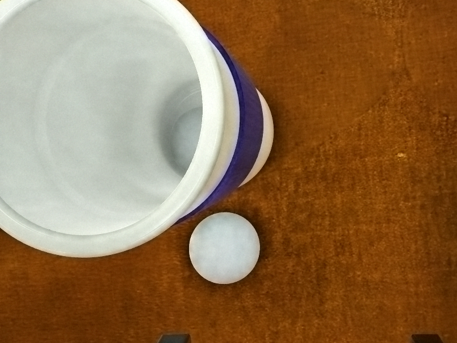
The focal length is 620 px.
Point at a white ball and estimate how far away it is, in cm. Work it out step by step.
Location: (217, 246)
Edges: (224, 212), (224, 283)
Size in the image = 283 - 212 = 71 px
Physical size ≈ 3.6 cm
Distance from the camera = focal length * physical size / size in the image = 620 * 3.6 / 71 = 31.4 cm
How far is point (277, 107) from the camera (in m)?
0.347
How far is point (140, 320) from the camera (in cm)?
35.4
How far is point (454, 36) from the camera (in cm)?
33.2
